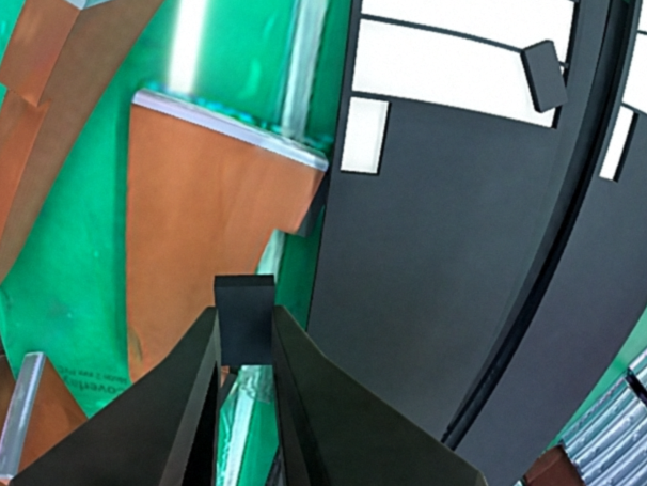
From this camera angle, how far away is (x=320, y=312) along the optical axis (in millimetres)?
191

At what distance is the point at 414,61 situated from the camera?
0.492 feet

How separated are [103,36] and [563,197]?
214mm

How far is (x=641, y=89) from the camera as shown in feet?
0.562

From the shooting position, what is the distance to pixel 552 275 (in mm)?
209

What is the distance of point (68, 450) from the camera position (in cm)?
4.5

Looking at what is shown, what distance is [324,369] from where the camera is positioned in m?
0.075

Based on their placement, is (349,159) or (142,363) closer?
(349,159)

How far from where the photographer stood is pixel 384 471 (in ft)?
0.156

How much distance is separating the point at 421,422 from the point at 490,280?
0.099 meters

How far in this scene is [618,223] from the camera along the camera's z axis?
0.201m

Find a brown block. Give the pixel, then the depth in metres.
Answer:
[72, 58], 0.093 metres

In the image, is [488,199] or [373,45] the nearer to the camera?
[373,45]

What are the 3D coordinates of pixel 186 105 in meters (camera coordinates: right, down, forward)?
(-0.051, -0.052, 0.154)

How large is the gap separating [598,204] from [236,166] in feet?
0.577

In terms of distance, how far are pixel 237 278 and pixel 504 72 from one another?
13.0cm

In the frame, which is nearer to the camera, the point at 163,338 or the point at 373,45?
the point at 373,45

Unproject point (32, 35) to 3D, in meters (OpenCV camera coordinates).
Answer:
(-0.067, -0.050, 0.079)
